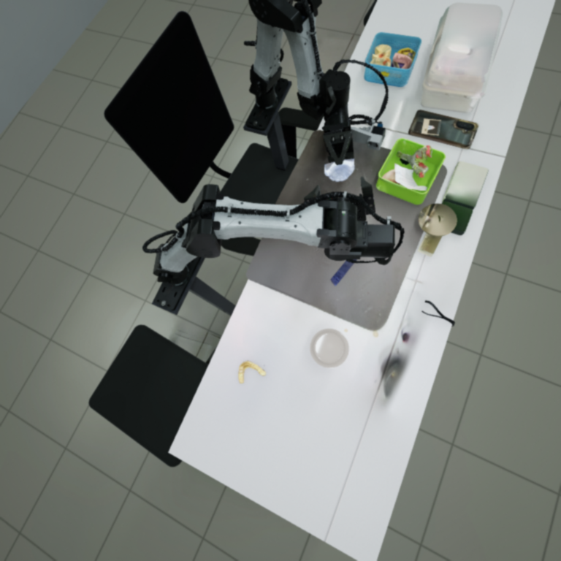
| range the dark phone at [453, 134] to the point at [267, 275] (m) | 0.66 |
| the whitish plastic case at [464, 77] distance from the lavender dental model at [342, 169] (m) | 0.42 |
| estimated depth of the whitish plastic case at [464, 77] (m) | 0.89 |
